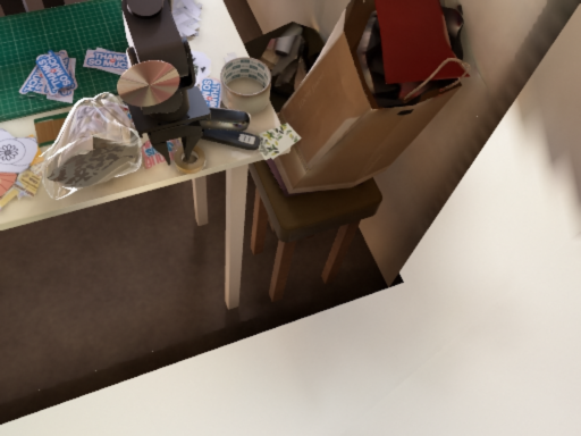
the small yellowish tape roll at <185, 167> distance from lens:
34.3 in
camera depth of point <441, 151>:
46.8 in
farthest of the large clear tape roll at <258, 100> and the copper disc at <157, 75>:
the large clear tape roll
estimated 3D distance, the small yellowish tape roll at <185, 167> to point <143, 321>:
31.0 in
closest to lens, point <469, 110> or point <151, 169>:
point <151, 169>
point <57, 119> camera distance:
35.5 in
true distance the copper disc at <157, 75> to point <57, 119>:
12.5 in
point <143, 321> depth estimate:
60.6 in
